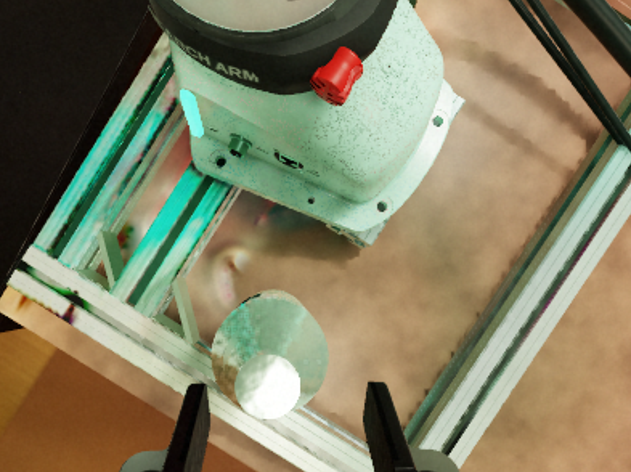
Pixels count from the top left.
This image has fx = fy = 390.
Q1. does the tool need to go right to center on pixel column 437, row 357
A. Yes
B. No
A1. A

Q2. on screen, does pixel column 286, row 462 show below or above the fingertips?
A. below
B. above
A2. A

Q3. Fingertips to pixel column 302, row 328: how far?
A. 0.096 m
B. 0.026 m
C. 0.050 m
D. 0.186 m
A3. C

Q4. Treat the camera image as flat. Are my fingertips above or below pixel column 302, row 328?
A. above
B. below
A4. B

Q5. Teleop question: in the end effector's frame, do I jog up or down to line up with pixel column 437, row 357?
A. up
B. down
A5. B

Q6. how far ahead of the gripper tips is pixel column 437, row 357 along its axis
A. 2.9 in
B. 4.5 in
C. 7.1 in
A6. C

